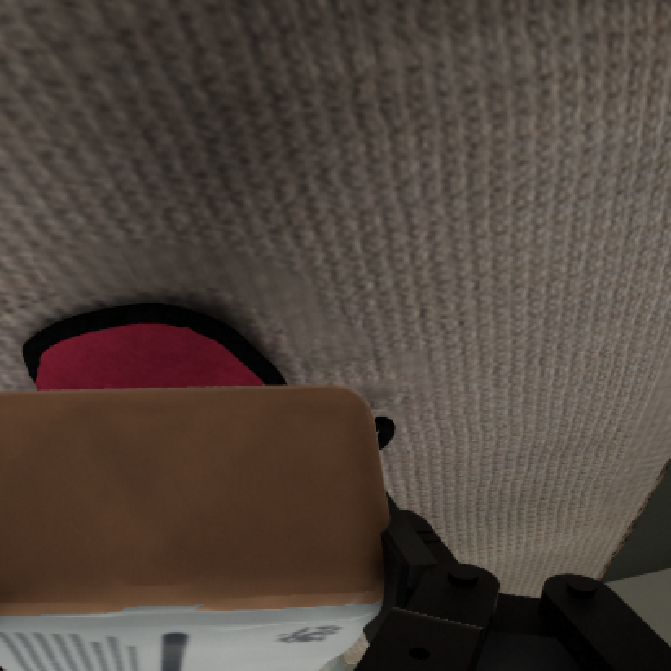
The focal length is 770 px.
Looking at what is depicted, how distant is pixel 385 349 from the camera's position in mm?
325

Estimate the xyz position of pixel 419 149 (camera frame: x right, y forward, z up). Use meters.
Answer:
(0.028, 0.238, 0.059)

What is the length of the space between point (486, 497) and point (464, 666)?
0.41 metres

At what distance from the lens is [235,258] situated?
0.26m

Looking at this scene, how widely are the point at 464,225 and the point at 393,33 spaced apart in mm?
87

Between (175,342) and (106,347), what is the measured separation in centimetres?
2.7

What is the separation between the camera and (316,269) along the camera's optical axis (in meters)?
0.28

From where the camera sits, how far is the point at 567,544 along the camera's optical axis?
0.59 metres

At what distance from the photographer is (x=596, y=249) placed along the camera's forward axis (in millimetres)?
289

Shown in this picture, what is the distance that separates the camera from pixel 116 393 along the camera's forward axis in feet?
0.45

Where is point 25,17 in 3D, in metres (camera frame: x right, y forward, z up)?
(-0.074, 0.175, 0.085)

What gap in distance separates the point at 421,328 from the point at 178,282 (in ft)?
0.34

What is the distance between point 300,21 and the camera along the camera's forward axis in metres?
0.19

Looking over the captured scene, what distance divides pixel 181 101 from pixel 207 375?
127mm

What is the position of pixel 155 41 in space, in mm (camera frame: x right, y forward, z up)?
(-44, 189, 79)

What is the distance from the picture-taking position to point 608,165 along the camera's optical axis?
252 mm

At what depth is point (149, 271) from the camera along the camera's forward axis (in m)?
0.26
